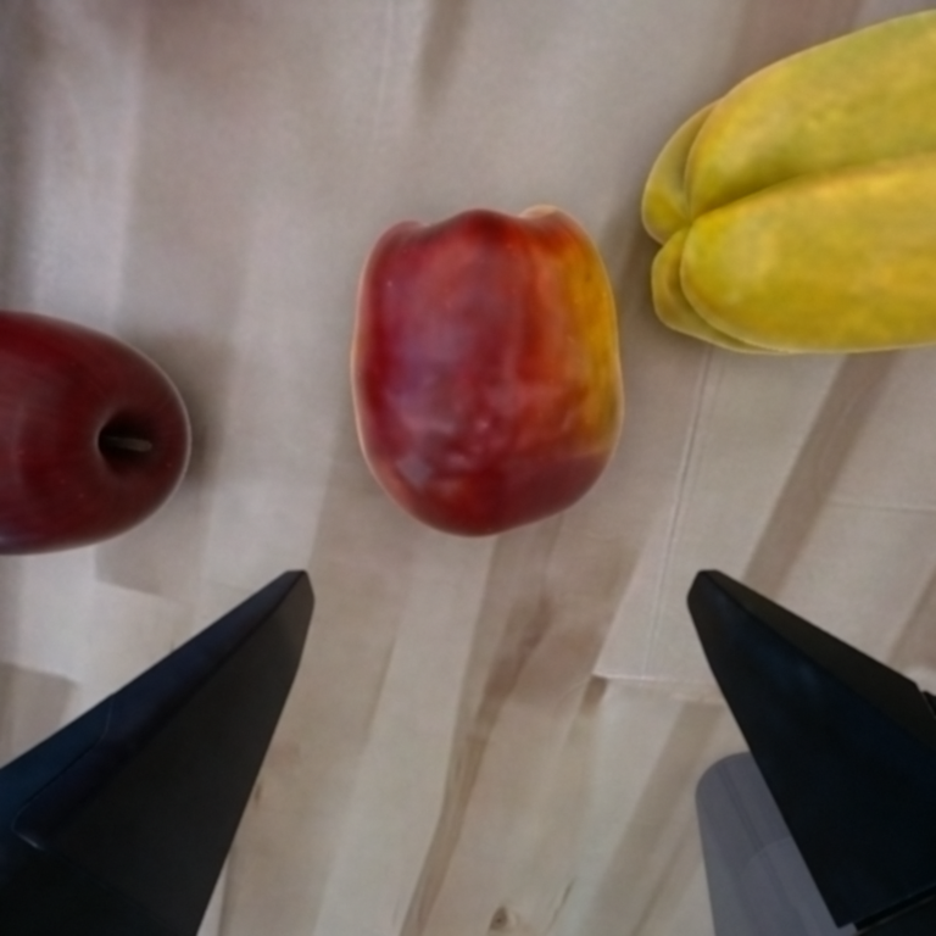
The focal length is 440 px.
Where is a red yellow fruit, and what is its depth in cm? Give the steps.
Pixel: (453, 405)
Edge pixels: (470, 209), (501, 533)
Apparent size = √((501 - 470)² + (533 - 209)²) = 325 px
Real size ≈ 7.6 cm
Distance from the camera = focal length × real size / apparent size = 440 × 7.6 / 325 = 10.3 cm
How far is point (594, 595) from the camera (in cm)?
18.8
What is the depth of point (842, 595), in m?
0.187
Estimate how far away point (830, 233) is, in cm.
9.6
